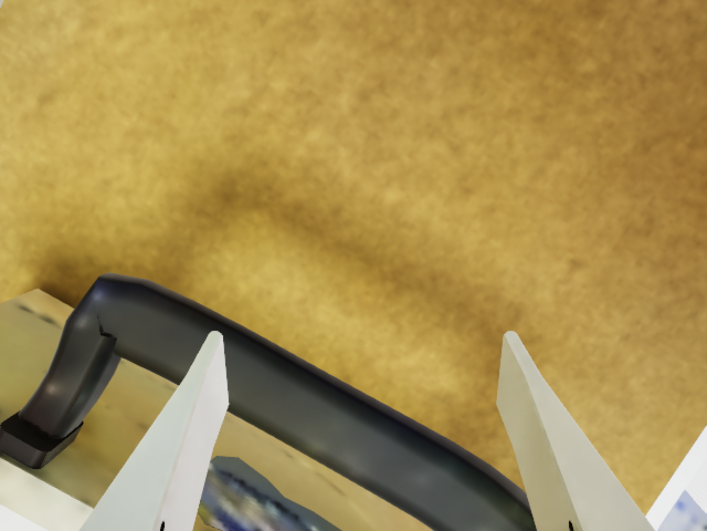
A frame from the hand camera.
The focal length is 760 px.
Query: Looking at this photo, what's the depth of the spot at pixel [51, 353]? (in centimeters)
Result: approximately 38.6 cm
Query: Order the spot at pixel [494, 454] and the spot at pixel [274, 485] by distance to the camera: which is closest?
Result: the spot at pixel [274, 485]
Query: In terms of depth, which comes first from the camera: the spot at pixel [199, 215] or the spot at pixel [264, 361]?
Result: the spot at pixel [264, 361]
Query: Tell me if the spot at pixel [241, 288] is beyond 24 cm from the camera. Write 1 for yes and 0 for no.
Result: 1
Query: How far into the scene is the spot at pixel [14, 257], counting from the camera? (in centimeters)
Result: approximately 45.2 cm
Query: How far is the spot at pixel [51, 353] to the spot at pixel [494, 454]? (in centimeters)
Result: approximately 26.0 cm
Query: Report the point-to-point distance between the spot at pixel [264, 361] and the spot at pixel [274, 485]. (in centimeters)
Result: approximately 11.1 cm
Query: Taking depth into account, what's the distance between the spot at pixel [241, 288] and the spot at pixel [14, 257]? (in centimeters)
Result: approximately 13.6 cm
